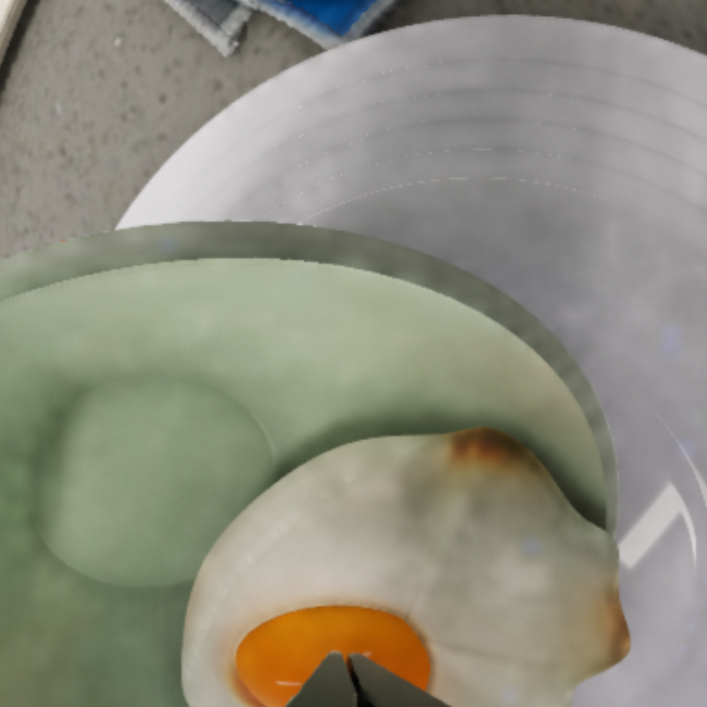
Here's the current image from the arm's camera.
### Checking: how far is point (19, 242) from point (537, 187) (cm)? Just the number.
19.1

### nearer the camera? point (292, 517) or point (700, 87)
point (700, 87)

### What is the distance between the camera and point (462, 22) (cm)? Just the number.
8.8

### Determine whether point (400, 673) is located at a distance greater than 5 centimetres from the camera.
Yes

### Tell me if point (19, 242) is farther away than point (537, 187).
Yes

